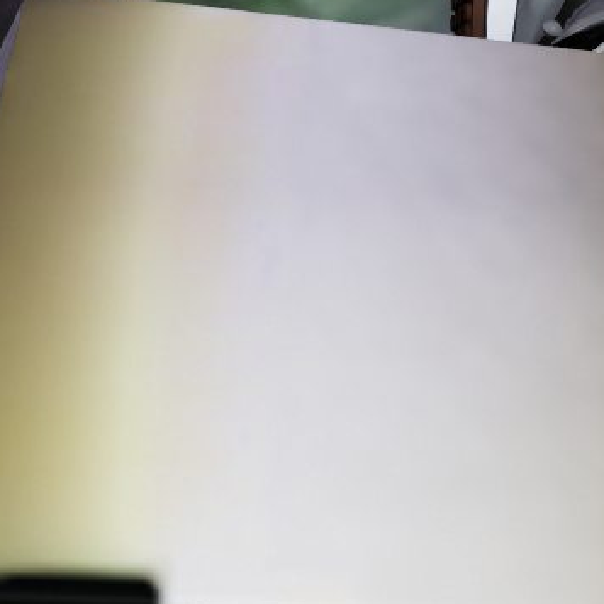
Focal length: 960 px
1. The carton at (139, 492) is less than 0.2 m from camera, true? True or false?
true
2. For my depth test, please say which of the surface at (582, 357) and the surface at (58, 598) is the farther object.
surface at (582, 357)
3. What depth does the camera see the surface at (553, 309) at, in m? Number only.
0.130
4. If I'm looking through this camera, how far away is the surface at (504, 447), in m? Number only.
0.116
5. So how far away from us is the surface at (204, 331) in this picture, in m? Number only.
0.120
